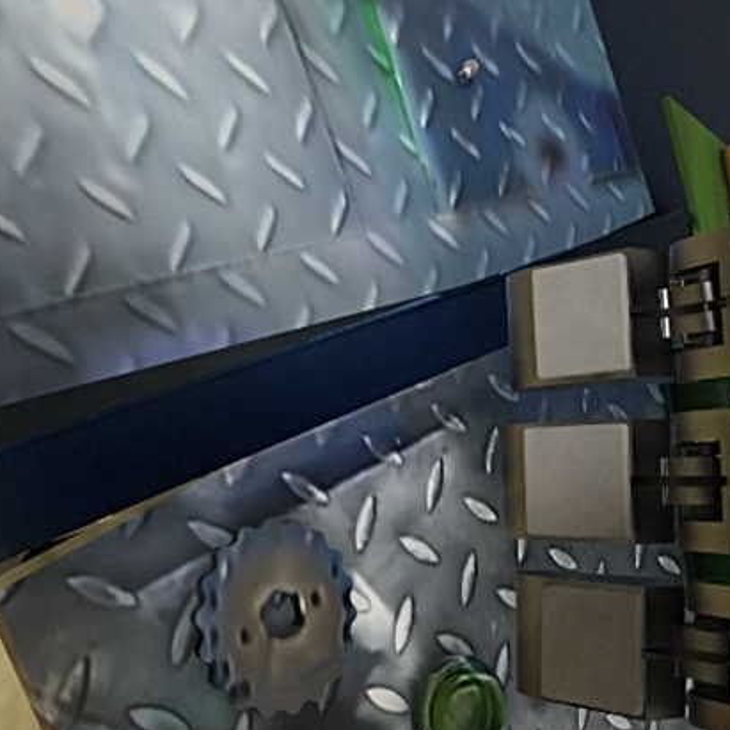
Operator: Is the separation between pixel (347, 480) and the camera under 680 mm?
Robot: yes
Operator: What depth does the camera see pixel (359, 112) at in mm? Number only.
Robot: 340
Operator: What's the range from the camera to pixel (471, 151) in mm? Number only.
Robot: 389
